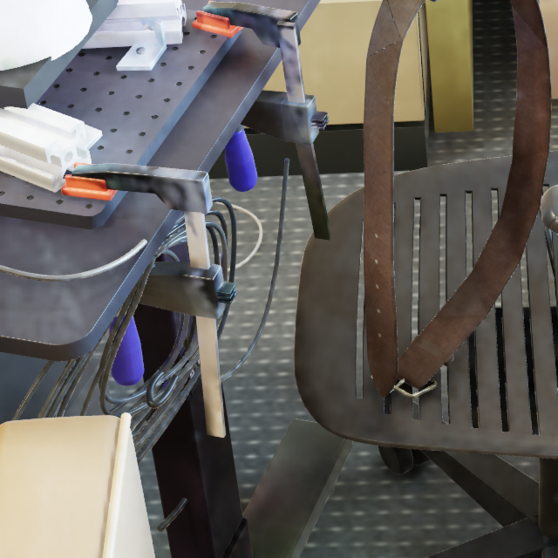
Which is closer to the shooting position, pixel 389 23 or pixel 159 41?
pixel 389 23

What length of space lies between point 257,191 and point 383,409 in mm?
1034

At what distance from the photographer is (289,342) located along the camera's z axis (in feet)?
8.475

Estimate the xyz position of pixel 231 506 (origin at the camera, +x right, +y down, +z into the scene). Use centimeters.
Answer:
(-4.5, 21.7, 203.7)

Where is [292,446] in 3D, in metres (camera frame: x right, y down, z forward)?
(0.015, 0.182, 2.313)

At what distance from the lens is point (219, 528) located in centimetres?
201.4

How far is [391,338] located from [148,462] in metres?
0.706

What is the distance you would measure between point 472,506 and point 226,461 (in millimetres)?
423

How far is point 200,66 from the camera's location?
1.792 meters

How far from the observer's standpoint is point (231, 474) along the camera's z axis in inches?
79.73

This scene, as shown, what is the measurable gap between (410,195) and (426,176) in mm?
30

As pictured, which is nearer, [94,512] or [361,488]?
[94,512]

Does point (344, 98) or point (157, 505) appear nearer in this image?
point (157, 505)

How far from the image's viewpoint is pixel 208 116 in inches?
69.04

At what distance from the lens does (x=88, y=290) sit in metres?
1.582

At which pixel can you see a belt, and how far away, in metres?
[387, 50], 1.659 metres

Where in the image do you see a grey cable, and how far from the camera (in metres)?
(14, 273), 1.556 metres

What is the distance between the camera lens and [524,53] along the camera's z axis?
1.798 m

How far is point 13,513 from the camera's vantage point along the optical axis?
1466 mm
